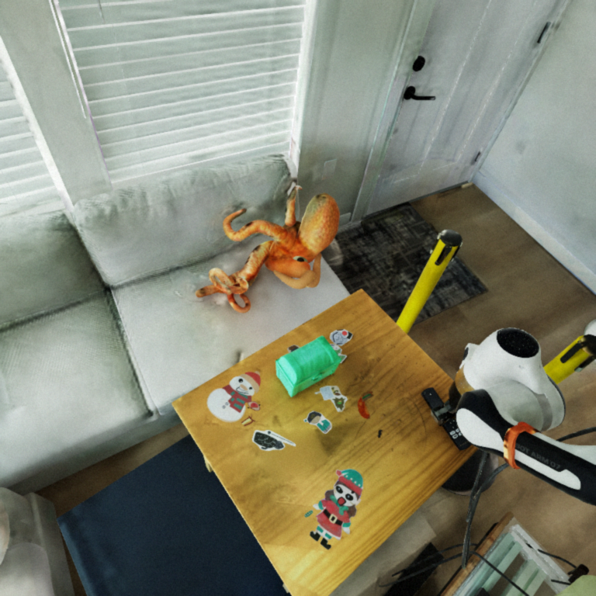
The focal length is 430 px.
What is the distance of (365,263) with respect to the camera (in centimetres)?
252.8

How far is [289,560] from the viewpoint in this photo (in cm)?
82.8

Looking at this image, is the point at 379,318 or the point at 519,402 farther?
the point at 379,318

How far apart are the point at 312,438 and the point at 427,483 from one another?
269 mm

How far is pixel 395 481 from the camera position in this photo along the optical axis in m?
0.935

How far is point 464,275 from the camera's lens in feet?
8.377

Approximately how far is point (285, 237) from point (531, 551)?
4.221 feet

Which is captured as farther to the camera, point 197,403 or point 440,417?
point 197,403

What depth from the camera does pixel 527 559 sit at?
1.053 m

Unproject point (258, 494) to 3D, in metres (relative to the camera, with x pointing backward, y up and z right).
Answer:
(-0.891, -0.409, -0.081)

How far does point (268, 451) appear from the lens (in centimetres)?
94.4

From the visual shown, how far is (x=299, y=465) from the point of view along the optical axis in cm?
93.4

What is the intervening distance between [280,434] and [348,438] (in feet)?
0.514

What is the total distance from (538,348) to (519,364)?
0.155 feet

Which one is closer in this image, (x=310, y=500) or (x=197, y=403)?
(x=310, y=500)

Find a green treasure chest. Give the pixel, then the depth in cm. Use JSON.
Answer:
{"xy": [308, 365], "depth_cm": 96.9}

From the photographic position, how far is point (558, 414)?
0.703 m

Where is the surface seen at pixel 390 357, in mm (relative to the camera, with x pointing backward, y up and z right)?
(-1116, -155, 242)
